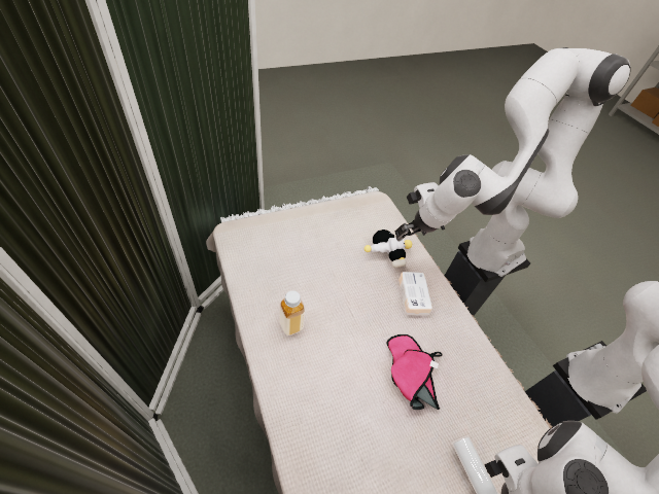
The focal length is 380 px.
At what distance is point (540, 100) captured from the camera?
2.971 ft

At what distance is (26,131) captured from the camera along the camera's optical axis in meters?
0.726

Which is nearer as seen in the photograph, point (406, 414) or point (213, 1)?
point (406, 414)

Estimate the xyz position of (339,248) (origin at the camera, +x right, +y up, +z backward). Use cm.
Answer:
(3.5, -0.6, -136.0)

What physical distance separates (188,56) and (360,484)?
128.1cm

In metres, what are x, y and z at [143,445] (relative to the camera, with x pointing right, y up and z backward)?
(-0.559, -0.597, -1.136)

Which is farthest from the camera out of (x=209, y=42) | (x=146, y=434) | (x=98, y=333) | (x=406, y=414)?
(x=146, y=434)

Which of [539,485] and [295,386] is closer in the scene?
[539,485]

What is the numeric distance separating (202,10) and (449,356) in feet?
4.150

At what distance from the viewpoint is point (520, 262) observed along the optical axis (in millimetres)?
1390

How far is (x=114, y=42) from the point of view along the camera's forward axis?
0.932 m

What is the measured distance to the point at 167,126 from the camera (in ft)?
3.922

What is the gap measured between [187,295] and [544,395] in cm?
147.8

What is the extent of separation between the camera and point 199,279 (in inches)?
70.92

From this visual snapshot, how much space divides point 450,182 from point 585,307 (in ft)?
6.060

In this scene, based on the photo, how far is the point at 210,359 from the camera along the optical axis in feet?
5.855

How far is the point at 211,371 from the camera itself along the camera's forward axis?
1.751 m
